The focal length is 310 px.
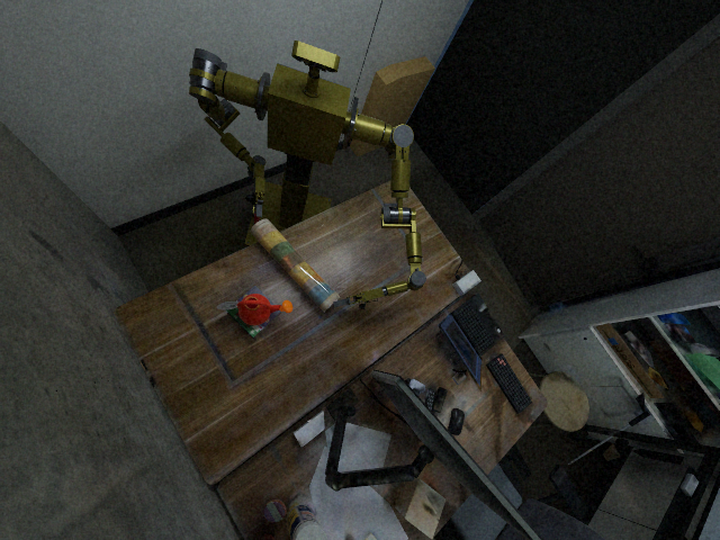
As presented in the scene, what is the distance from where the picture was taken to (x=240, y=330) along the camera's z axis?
49.92 inches

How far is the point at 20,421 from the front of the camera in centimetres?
49.1

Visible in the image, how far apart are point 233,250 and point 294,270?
1128 mm

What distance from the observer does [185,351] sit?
1.189m

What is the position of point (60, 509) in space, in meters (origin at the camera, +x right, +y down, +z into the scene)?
(-0.453, 0.361, 0.470)

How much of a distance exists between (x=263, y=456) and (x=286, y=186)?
125.4 cm

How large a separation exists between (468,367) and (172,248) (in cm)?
201.2

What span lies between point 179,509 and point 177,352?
1.738 feet

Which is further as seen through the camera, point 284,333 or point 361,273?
point 361,273

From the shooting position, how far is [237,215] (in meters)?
2.342

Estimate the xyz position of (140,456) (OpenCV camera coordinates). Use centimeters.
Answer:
(-54.8, 46.4, 77.4)

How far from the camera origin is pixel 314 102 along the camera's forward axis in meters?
1.179

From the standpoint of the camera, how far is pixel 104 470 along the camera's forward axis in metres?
0.614

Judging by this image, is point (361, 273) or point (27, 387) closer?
point (27, 387)

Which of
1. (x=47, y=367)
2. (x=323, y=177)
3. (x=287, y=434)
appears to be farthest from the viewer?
(x=323, y=177)

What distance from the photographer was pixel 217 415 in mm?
1149

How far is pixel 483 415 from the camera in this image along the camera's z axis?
149.0 centimetres
